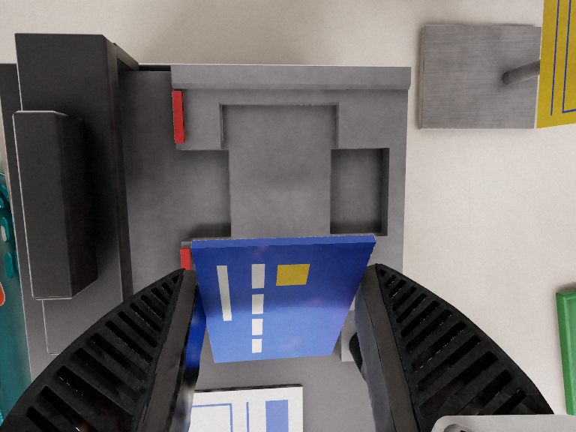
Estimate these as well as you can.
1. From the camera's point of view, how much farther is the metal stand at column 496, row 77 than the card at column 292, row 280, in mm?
by 215 millimeters
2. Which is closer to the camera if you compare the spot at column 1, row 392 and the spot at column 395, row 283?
Looks like the spot at column 395, row 283.
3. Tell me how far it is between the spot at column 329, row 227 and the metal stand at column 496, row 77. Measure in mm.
Straight line: 255 millimeters.
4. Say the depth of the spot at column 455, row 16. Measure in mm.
335 millimeters.
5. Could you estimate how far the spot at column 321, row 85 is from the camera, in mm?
Close to 180 millimeters.
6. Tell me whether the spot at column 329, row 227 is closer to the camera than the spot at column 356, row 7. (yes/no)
Yes
